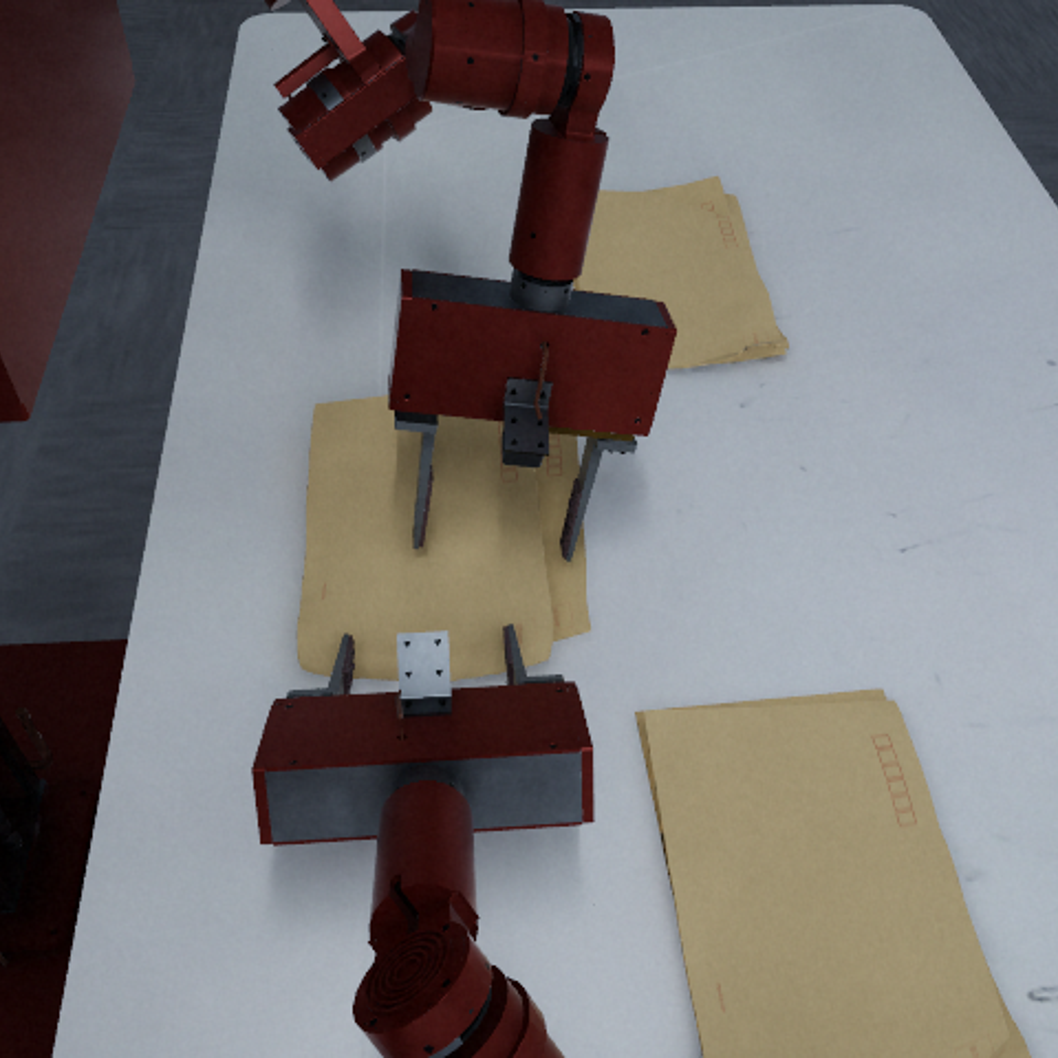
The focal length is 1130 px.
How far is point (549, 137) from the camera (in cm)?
60.2
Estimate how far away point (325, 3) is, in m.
0.78
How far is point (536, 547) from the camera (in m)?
0.77
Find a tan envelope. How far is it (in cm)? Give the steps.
Pixel: (799, 902)
Edges: (674, 907), (949, 862)
Size in pixels = √((949 − 674)² + (907 − 862)²) = 279 px
Physical size ≈ 16.0 cm
Depth = focal length × physical size / size in pixels = 1130 × 16.0 / 279 = 64.8 cm
